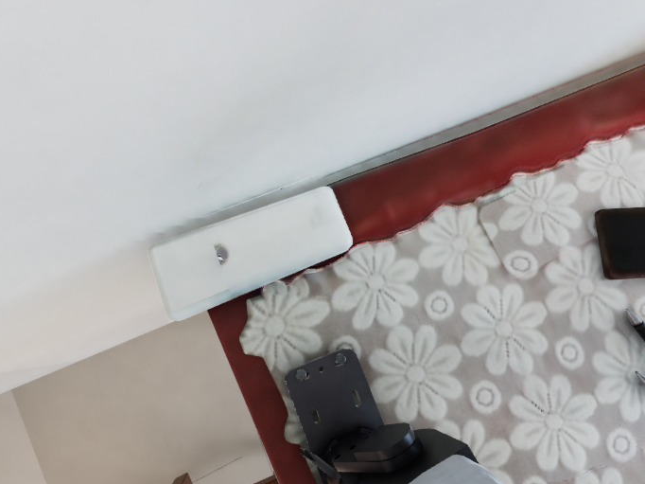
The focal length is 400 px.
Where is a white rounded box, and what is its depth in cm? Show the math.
Location: (200, 283)
Endpoints: (157, 285), (345, 221)
Span in pixels = √((345 − 157)² + (285 − 221)²) = 199 px
Actual span ≈ 18.7 cm
Distance from the camera = focal length × actual span / span in pixels = 400 × 18.7 / 199 = 37.6 cm
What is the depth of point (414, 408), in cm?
38.5
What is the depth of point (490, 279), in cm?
41.2
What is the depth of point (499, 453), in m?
0.383
